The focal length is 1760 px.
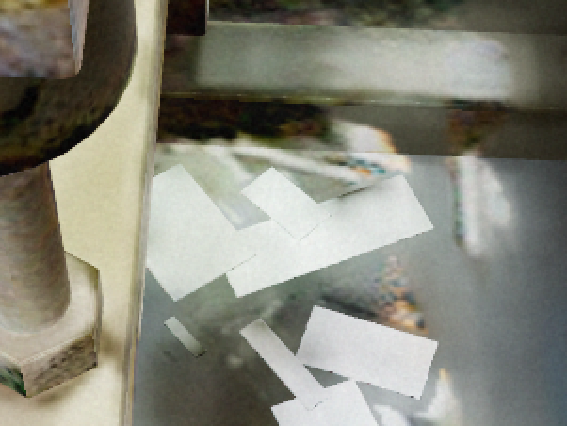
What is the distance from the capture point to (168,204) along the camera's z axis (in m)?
0.271

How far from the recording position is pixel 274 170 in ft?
0.901

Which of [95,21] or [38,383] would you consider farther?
[38,383]

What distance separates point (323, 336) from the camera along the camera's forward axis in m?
0.259

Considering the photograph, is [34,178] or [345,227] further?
[345,227]

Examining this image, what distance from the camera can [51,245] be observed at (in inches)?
7.07

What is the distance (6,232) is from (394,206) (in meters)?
0.109

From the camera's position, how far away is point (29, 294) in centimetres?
18.3

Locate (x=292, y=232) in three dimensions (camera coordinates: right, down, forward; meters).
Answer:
(0.001, 0.003, 0.268)

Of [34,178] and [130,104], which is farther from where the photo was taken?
[130,104]

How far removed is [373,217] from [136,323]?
0.077m

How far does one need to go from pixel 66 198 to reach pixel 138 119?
1.4cm

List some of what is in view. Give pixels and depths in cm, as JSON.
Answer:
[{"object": "white scraps", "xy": [355, 217], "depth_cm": 27.1}]

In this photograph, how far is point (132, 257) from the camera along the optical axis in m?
0.204

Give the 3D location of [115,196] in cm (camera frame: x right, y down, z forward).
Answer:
(-2.0, -0.2, 20.8)

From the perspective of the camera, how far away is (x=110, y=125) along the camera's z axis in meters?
0.215

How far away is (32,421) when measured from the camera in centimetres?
19.2
